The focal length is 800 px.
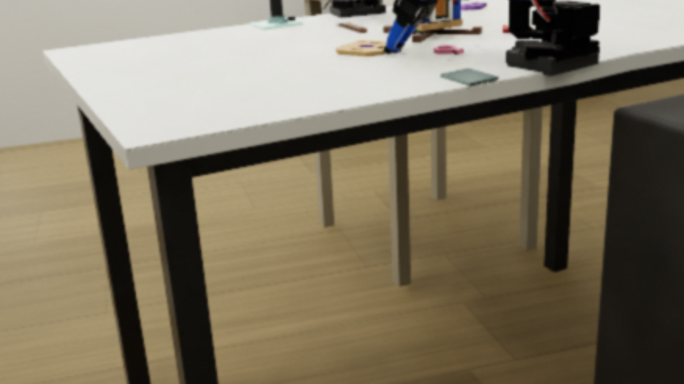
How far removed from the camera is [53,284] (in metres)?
2.195

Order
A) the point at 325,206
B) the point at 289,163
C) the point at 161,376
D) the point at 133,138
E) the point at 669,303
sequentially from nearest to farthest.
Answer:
the point at 133,138 < the point at 669,303 < the point at 161,376 < the point at 325,206 < the point at 289,163

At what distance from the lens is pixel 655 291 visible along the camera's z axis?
1.125m

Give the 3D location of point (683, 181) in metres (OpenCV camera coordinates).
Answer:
(0.441, -0.013, 1.042)

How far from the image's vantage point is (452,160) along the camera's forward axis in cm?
300.8

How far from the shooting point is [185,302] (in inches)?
39.57

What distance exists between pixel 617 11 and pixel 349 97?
0.748m

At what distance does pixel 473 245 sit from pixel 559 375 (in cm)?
66.1

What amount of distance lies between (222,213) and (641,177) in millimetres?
1725

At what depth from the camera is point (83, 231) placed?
254.0cm

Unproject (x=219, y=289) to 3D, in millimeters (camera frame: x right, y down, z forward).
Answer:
(-327, 260, 2120)

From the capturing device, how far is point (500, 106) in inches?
45.31

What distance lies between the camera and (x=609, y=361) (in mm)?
1241

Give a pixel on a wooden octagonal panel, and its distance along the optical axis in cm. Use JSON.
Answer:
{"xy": [378, 49], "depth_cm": 126.7}

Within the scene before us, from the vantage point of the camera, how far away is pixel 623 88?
49.10 inches

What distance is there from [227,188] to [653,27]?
1785mm

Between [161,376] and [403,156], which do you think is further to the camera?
[403,156]

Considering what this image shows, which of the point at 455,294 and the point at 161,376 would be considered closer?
the point at 161,376
